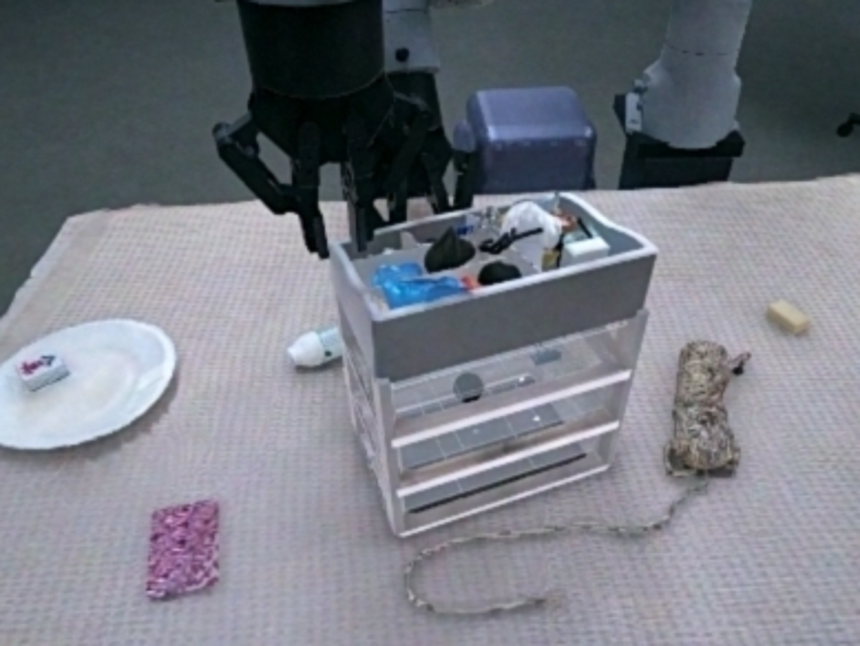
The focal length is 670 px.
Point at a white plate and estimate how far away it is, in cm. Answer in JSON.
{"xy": [124, 390], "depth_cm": 71.9}
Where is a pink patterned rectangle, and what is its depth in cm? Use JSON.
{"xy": [171, 543], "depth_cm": 58.1}
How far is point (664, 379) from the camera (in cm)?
72.2
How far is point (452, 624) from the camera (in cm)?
52.8
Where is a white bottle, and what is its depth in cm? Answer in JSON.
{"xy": [317, 346], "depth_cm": 72.5}
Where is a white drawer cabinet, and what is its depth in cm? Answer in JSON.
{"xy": [514, 332], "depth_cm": 47.7}
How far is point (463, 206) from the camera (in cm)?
64.0
